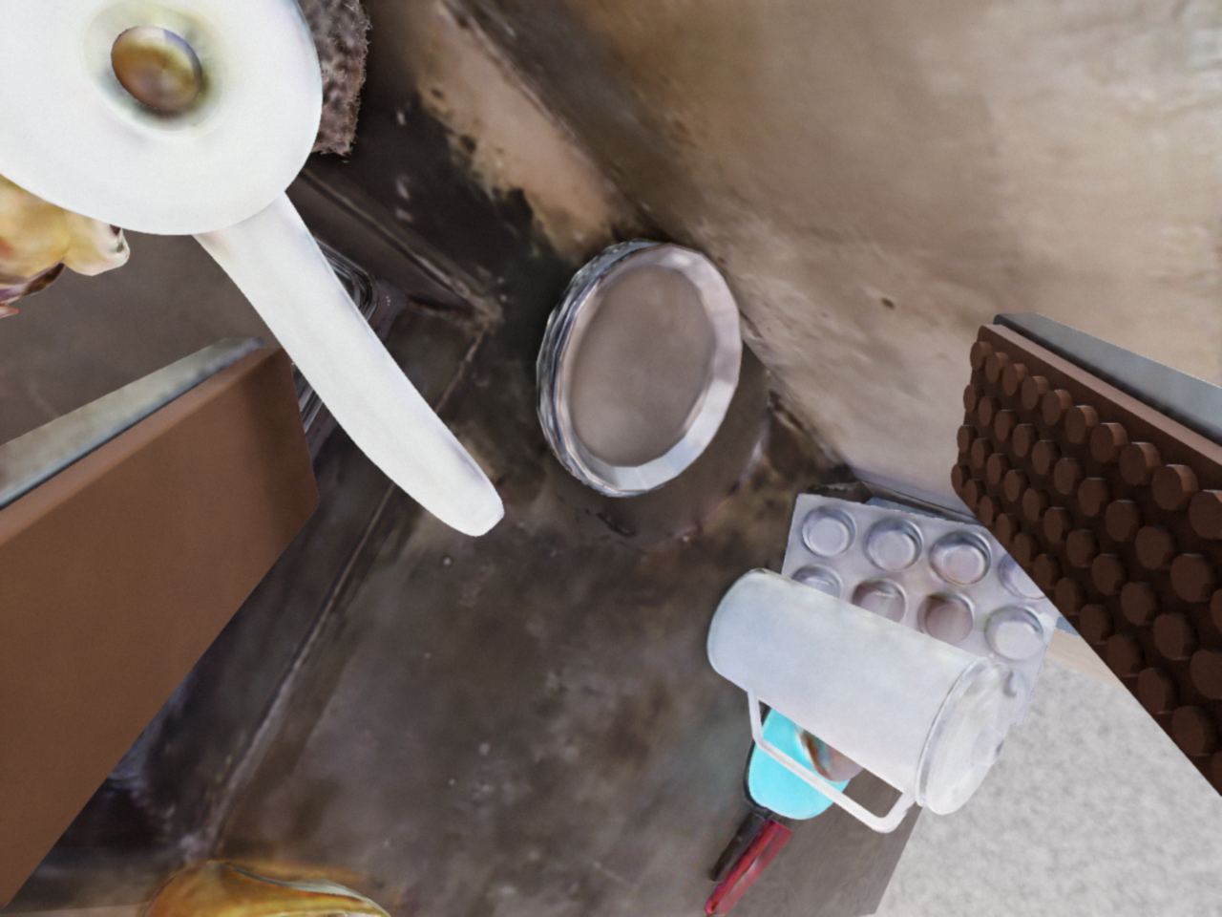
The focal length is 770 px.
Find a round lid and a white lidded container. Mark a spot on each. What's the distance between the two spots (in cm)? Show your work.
Round lid: at (986, 728), depth ≈ 73.5 cm
White lidded container: at (834, 643), depth ≈ 78.7 cm
Gap in the image plane ≈ 14.7 cm
Depth gap = 78.7 - 73.5 = 5.2 cm
Distance = √(gap in the image plane² + depth gap²) = √(14.7² + 5.2²) = 15.6 cm
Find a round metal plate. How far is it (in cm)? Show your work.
Position in the image: (645, 347)
Edges: (608, 488), (690, 248)
Size in pixels = √((690 - 608)² + (488 - 248)²) = 254 px
True size ≈ 20.5 cm
Depth = focal length × true size / size in pixels = 770 × 20.5 / 254 = 62.1 cm
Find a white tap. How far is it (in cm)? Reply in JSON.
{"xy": [105, 141], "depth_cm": 5.7}
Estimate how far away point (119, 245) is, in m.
0.09
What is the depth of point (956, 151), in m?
0.38
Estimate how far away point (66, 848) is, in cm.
46.1
